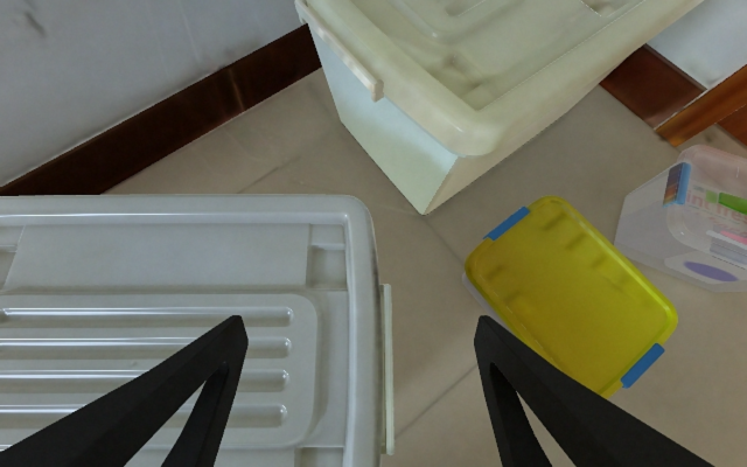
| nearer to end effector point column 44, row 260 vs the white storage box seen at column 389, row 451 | The white storage box seen at column 389, row 451 |
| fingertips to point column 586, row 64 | 15.4 in |
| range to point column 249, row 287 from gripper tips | 10.7 in |
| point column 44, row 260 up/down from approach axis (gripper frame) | Down: 4.7 in |
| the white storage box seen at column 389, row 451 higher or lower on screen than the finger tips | Lower |
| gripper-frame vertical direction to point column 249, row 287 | Down |
